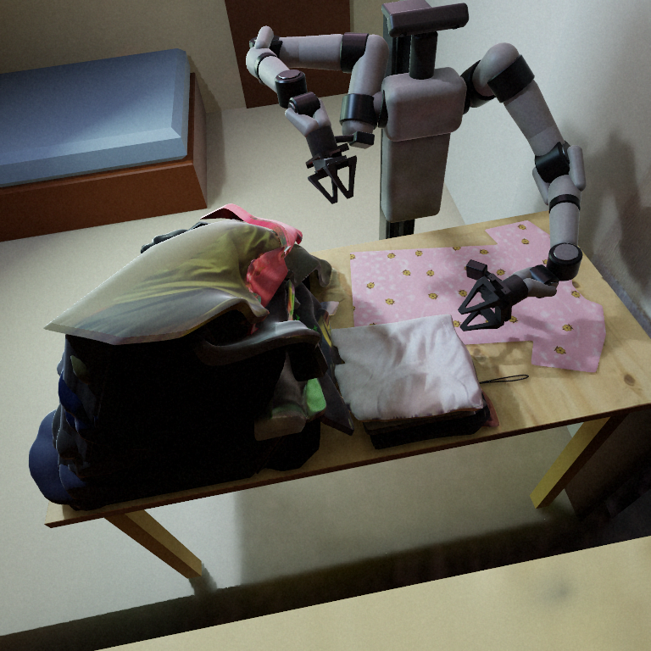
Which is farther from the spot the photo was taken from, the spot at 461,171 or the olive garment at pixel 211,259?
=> the spot at 461,171
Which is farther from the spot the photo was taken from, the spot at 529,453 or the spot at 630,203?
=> the spot at 529,453
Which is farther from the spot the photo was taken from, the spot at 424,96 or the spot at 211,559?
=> the spot at 211,559
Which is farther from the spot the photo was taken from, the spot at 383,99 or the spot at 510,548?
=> the spot at 510,548
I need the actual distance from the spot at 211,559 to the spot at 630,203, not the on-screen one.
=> about 1.63 m
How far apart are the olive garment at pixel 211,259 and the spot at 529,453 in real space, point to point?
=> about 1.44 m
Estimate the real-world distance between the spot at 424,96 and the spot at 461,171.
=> about 1.45 m
